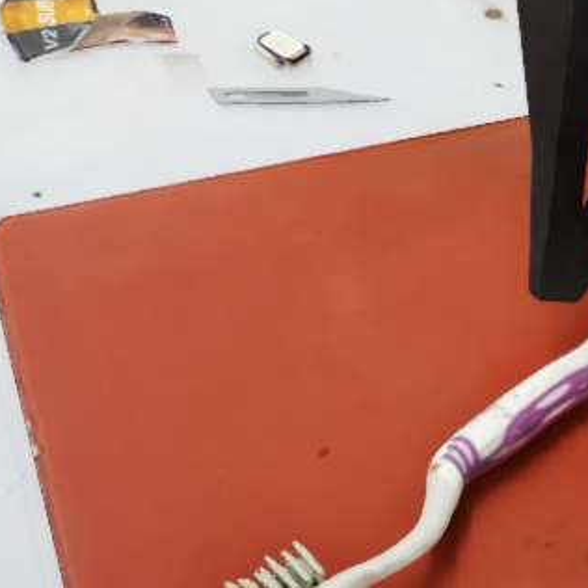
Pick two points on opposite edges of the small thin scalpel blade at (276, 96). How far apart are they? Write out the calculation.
True size ≈ 3.9 cm
Endpoints: (212, 96), (380, 96)
Size in pixels = 380 − 212 = 168 px
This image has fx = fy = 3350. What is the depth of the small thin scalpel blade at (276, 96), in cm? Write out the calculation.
Depth = focal length × true size / size in pixels = 3350 × 3.9 / 168 = 77.8 cm
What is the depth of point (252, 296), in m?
0.71
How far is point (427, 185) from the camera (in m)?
0.74
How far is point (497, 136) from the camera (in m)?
0.75
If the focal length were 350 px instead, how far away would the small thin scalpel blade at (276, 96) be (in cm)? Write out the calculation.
Depth = focal length × true size / size in pixels = 350 × 3.9 / 168 = 8.1 cm
